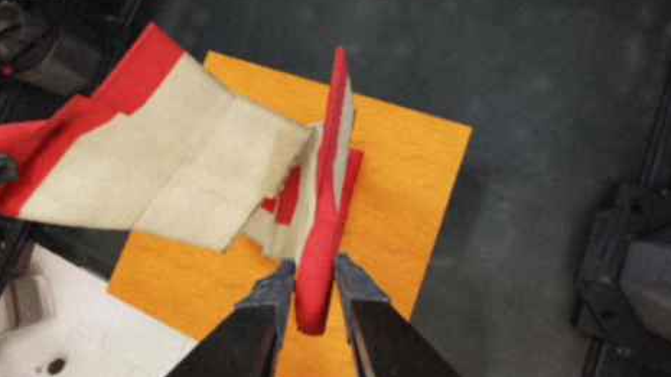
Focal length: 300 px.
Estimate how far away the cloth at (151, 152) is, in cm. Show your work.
Actual span ≈ 28.3 cm
Edge pixels: (15, 122), (351, 197)
Apparent span = sqrt((351 - 15)^2 + (197 - 122)^2) = 344 px
Distance = focal length * actual span / apparent span = 300 * 28.3 / 344 = 24.7 cm
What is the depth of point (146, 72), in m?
0.17
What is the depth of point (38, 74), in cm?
46.5
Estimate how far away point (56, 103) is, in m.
0.53
